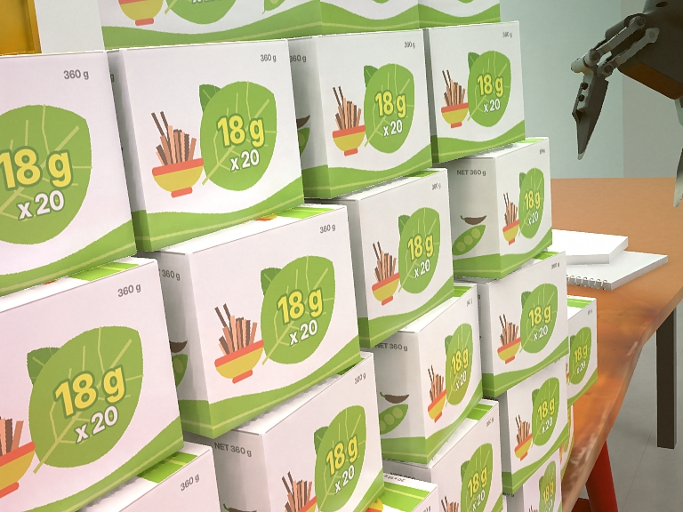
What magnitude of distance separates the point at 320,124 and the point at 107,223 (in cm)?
12.0

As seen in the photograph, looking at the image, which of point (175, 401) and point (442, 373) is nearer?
point (175, 401)

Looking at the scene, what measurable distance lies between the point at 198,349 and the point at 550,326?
30.4cm

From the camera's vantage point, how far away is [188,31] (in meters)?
0.41

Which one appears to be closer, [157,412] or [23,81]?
[23,81]

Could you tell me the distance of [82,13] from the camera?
1.37 metres

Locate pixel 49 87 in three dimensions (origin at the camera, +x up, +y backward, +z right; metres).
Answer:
(0.054, -0.270, -0.093)

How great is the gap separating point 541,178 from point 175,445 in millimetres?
322

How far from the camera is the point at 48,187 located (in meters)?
0.27

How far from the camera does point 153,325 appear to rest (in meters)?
0.29

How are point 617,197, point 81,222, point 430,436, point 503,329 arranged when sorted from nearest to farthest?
point 81,222 < point 430,436 < point 503,329 < point 617,197

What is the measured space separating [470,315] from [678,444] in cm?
186.2

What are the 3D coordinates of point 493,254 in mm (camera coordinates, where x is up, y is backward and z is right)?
(1, -491, 88)

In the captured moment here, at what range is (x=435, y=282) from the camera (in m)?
0.45

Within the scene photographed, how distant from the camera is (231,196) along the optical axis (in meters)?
0.34

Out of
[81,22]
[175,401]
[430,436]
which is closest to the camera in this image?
[175,401]

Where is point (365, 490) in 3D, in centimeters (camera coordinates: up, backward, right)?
(-10.9, -39.3, 1.1)

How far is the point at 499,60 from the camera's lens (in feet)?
1.62

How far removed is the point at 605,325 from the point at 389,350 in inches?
27.11

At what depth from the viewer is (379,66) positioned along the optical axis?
0.41 metres

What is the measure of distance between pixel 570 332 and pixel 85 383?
45.1 cm

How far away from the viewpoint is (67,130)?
0.28 m
